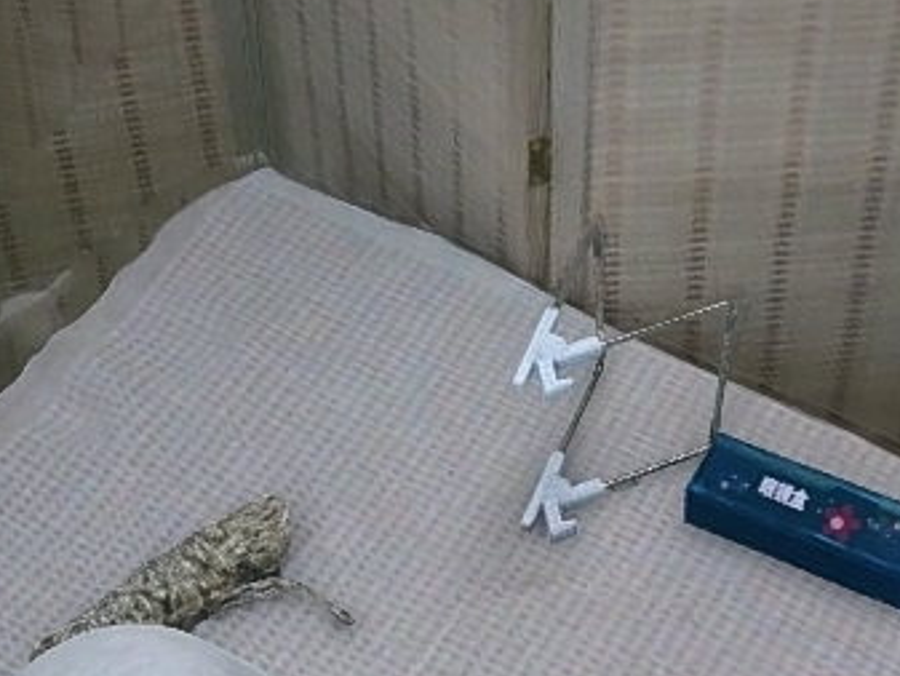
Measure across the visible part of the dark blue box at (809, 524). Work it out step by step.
Actual size ≈ 6.9 cm
Edge pixels: (794, 566), (830, 473)
Size in pixels = √((830 - 794)² + (566 - 473)²) = 100 px
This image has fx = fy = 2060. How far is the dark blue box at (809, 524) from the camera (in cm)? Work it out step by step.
Distance = focal length · actual size / size in pixels = 2060 · 6.9 / 100 = 142.1 cm
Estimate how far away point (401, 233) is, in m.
1.62
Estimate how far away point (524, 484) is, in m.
1.45
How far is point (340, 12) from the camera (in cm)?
167.6
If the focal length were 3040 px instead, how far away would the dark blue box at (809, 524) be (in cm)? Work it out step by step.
Distance = focal length · actual size / size in pixels = 3040 · 6.9 / 100 = 209.8 cm
